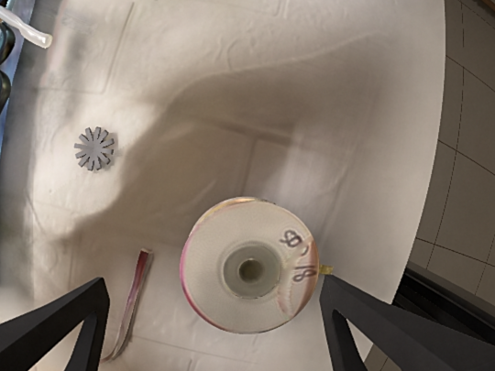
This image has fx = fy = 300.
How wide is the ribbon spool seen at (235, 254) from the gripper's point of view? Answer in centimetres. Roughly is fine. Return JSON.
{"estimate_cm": 7}
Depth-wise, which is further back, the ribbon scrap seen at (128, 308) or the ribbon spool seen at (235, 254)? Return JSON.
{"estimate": "ribbon scrap"}
